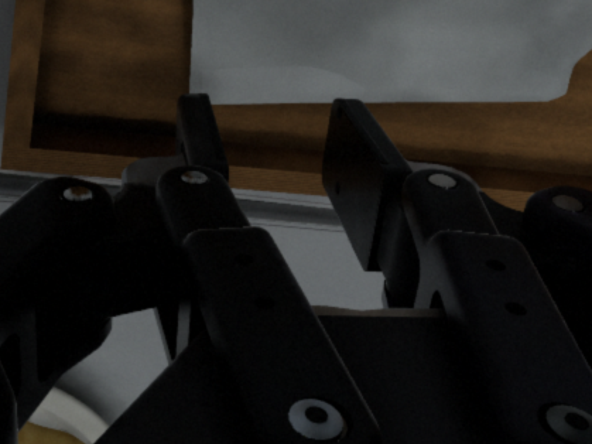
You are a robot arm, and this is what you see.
Hey, which is nearer the camera, the surface at (465, 26) or the surface at (218, 193)?
The surface at (218, 193)
From where this photo was taken, how far away is the surface at (574, 347)?
96 millimetres
What's the depth to the surface at (529, 396)?
87 millimetres
Is the surface at (231, 426) nearer to the point the photo was taken from than the surface at (441, 280)?
Yes
